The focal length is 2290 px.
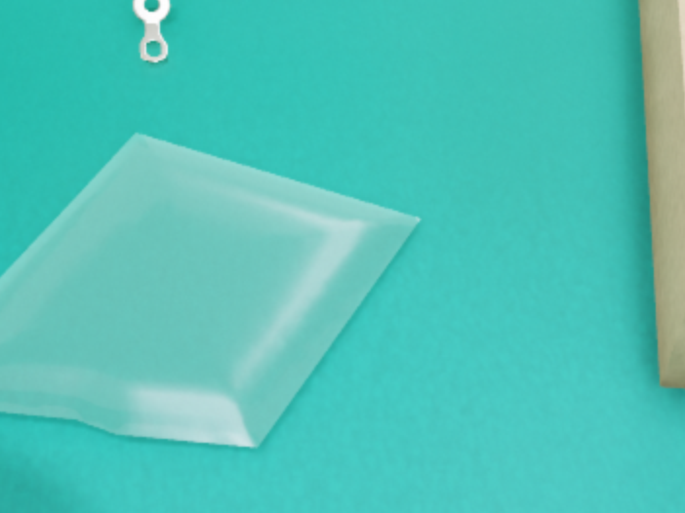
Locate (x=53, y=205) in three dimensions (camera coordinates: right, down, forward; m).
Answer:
(-0.070, -0.012, 0.562)

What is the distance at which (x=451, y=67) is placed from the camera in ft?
1.985

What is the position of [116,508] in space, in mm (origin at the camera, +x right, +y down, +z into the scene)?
(-50, 56, 510)

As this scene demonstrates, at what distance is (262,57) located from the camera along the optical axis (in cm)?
60.1

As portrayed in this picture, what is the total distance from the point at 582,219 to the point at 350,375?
3.11 inches

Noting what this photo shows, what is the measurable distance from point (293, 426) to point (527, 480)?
0.181 feet

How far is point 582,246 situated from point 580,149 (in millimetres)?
33

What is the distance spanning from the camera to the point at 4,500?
0.508 meters

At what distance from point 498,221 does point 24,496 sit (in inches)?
5.53

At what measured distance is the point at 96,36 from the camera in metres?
0.600

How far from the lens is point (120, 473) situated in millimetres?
516

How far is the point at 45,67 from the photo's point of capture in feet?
1.938

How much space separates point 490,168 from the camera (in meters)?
0.584

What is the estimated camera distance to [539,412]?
1.762ft
